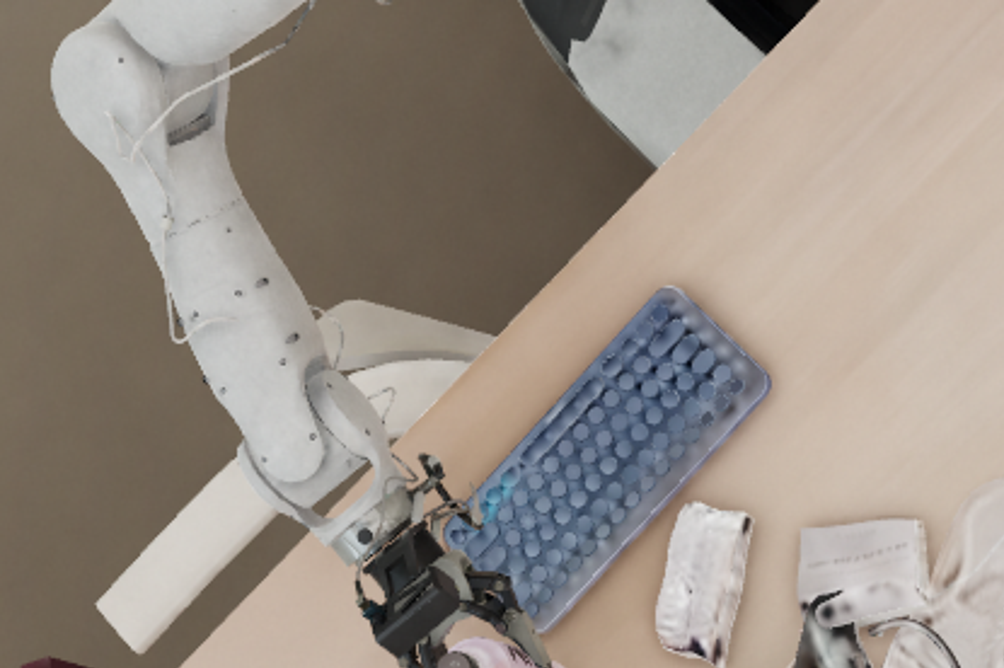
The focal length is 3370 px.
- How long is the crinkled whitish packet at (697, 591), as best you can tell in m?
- I'd put the crinkled whitish packet at (697, 591) at 0.12 m.
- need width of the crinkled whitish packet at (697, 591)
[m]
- Probably around 0.06 m.
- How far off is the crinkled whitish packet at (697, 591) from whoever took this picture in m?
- Somewhere near 2.64 m.
